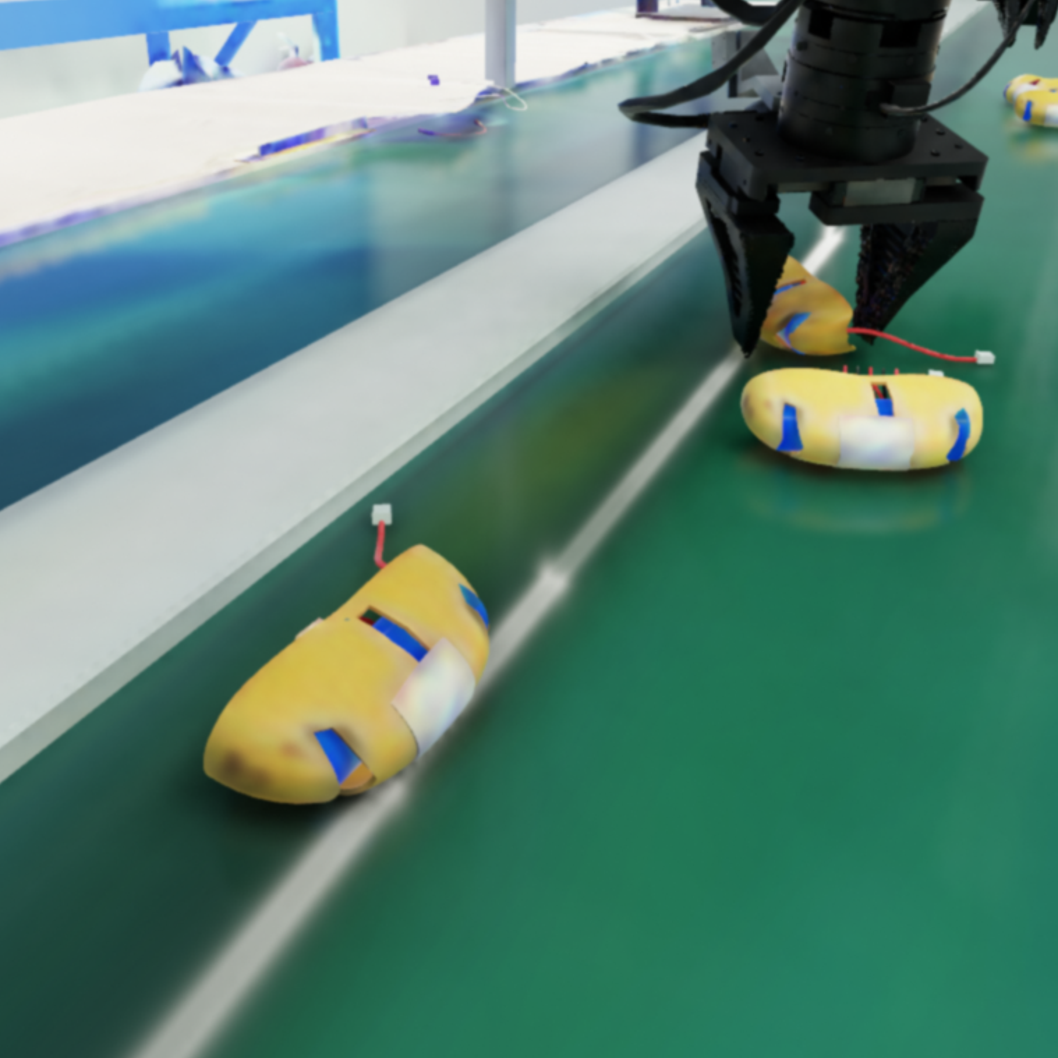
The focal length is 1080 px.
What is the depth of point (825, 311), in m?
0.494
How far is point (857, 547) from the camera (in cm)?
35.7
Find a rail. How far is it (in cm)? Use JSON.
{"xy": [317, 439], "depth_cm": 39.9}
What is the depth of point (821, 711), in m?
0.283
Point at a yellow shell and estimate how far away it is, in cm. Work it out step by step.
Position in the image: (842, 425)
Opposite edges: (741, 411), (982, 424)
Size in the image = sqrt((982 - 741)^2 + (424 - 411)^2) = 241 px
Actual size: about 8.7 cm
Distance from the camera = focal length * actual size / size in the image = 1080 * 8.7 / 241 = 39.0 cm
